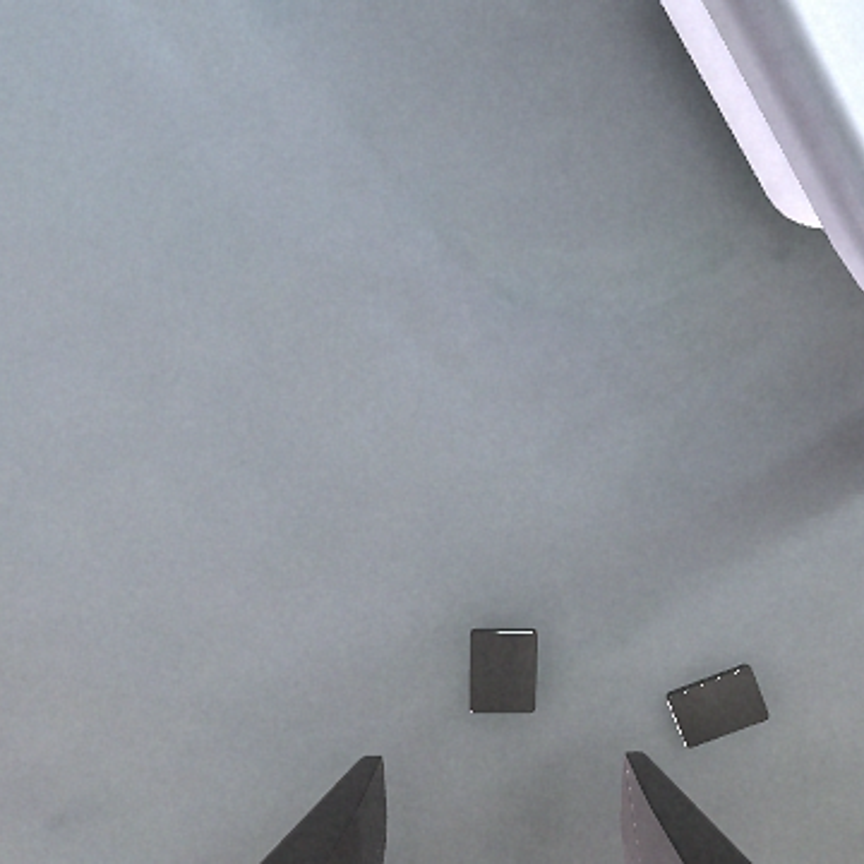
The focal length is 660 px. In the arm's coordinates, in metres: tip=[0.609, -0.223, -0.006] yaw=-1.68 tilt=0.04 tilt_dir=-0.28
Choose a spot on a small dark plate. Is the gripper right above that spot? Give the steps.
Small dark plate: at (517, 666)
Going straight down, the gripper lands at: (502, 659)
Error right in the picture ≈ 0.003 m
Error up in the picture ≈ -0.002 m
Picture right, in the arm's axes = (cos(yaw), sin(yaw)) = (cos(-1.68), sin(-1.68)) = (-0.109, -0.994)
Picture up, in the arm's axes = (-sin(yaw), cos(yaw)) = (0.994, -0.109)
Move = error right × picture right + error up × picture up = 0.003 × (-0.109, -0.994) + (-0.002) × (0.994, -0.109) = (-0.002, -0.003) m
New position = tip + move = (0.609, -0.223) + (-0.002, -0.003) = (0.607, -0.226) m
Length of the move = √((-0.002)² + (-0.003)²) = 0.004 m
Lined up (within 0.02 m)? 0.004 < 0.02, so yes
